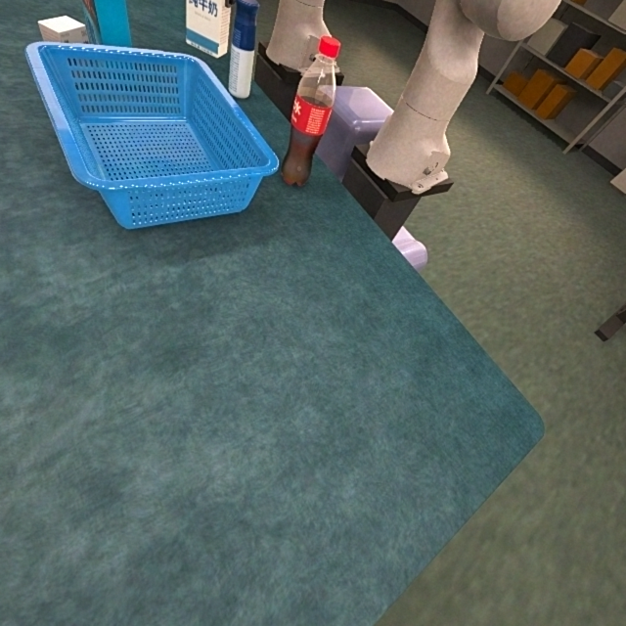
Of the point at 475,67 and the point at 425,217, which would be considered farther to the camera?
the point at 425,217

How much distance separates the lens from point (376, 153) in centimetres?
71.9

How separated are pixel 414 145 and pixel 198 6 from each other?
45.8 cm

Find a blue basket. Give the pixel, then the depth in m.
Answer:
(56, 79), 0.515 m

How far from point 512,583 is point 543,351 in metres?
1.086

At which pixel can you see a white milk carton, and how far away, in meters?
(200, 27), 0.581 meters

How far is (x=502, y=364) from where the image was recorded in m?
1.553

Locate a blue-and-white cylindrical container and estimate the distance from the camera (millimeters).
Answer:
[246, 52], 704 millimeters

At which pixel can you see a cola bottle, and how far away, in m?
[303, 131], 0.558 m

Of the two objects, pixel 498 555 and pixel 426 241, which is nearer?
pixel 498 555

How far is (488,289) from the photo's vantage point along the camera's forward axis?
184.6 centimetres

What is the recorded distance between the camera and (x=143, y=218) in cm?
46.2

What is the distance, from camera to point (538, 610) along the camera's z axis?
39.99 inches

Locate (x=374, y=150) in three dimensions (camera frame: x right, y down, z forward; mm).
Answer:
(137, -365, 727)

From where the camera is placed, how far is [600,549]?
1.185 meters

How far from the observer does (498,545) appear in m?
1.090

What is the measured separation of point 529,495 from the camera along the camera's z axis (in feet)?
4.008

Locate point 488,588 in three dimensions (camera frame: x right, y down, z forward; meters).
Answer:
(0.546, 0.857, 1.010)

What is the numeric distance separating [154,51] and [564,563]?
1837 millimetres

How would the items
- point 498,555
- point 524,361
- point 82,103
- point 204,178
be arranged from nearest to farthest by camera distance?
point 204,178, point 82,103, point 498,555, point 524,361

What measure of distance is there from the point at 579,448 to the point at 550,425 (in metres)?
0.145
